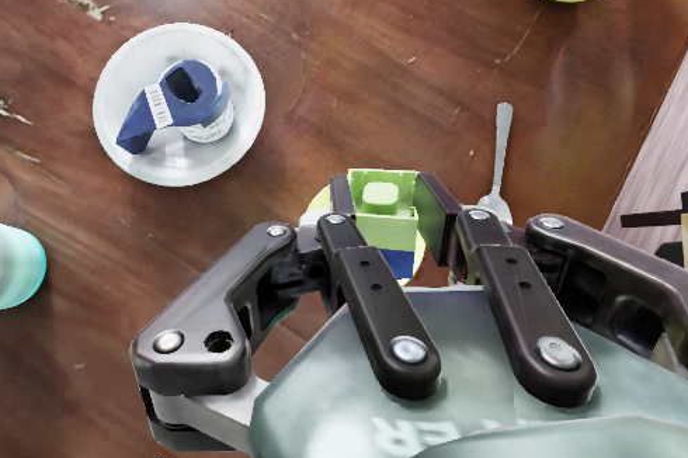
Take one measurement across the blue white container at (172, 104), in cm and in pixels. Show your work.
Physical size: about 7.5 cm
Edges: (129, 111), (230, 96)
Apparent size = sqrt((230 - 129)^2 + (111 - 96)^2) = 102 px
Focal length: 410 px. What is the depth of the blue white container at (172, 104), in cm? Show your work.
Distance = focal length * physical size / apparent size = 410 * 7.5 / 102 = 30.1 cm
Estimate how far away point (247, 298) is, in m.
0.104
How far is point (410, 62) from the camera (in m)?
0.364
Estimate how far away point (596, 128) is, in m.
0.350
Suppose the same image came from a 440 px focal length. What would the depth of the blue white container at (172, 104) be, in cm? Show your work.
Distance = focal length * physical size / apparent size = 440 * 7.5 / 102 = 32.4 cm
